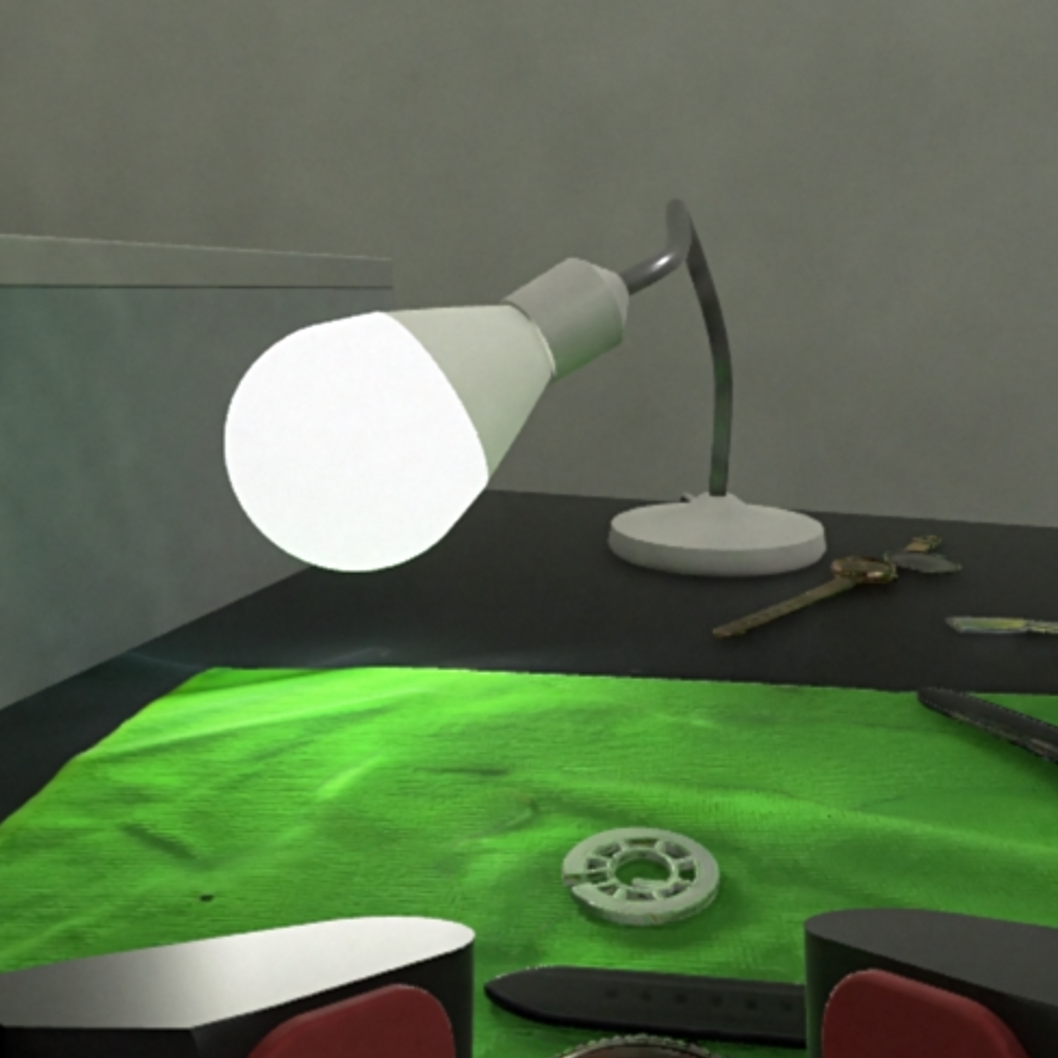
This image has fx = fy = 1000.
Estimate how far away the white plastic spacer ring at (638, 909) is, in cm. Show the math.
Real span ~ 3.7 cm
Edge pixels: (563, 876), (719, 876)
Span in the image = 719 - 563 = 156 px
Distance from the camera = focal length * real span / span in the image = 1000 * 3.7 / 156 = 23.7 cm
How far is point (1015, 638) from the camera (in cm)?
41.9
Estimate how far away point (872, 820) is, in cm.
27.1
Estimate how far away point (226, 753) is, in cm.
30.9
